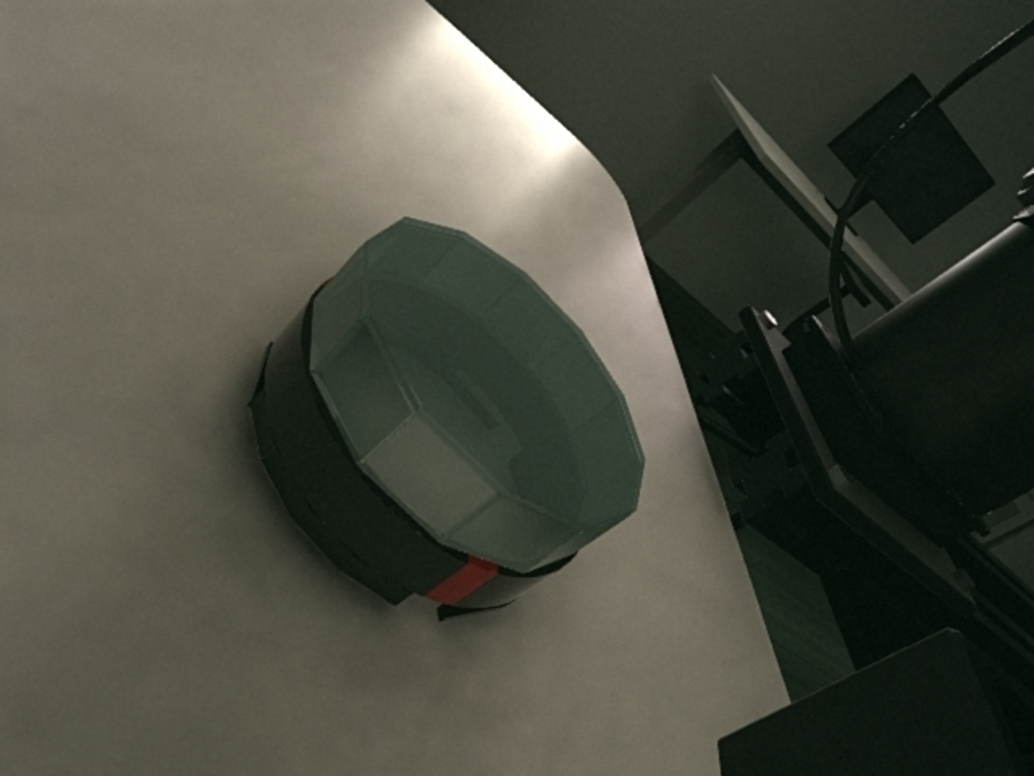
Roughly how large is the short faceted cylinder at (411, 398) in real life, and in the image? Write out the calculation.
Actual span ≈ 8.1 cm
Endpoints: (313, 292), (565, 564)
Span in pixels = √((565 − 313)² + (564 − 292)²) = 371 px
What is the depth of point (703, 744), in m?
0.215
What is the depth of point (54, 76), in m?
0.192
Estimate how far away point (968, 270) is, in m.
0.302
